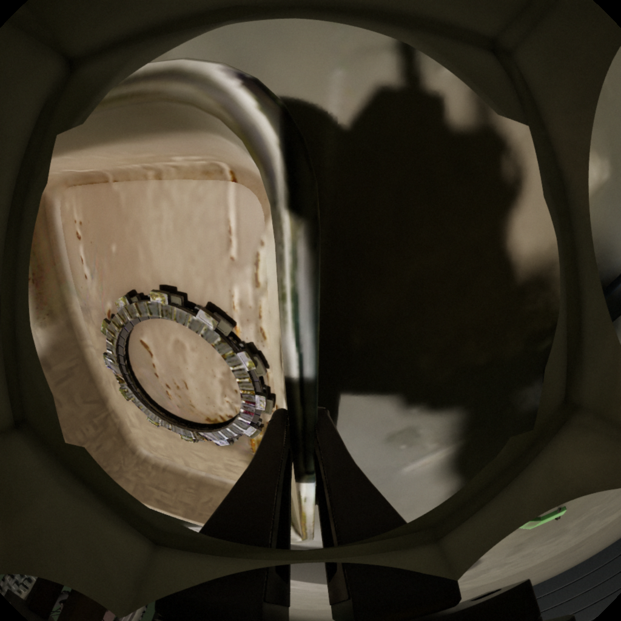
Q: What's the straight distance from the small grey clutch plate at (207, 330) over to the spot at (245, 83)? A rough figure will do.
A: about 12 cm
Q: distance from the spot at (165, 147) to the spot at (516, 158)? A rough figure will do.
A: about 15 cm
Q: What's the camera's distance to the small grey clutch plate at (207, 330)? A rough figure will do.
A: about 14 cm
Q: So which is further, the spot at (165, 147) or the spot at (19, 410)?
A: the spot at (165, 147)
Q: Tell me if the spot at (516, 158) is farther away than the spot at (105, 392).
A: nope
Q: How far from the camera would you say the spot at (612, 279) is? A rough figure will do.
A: about 11 cm
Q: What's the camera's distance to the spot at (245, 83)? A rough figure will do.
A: about 4 cm
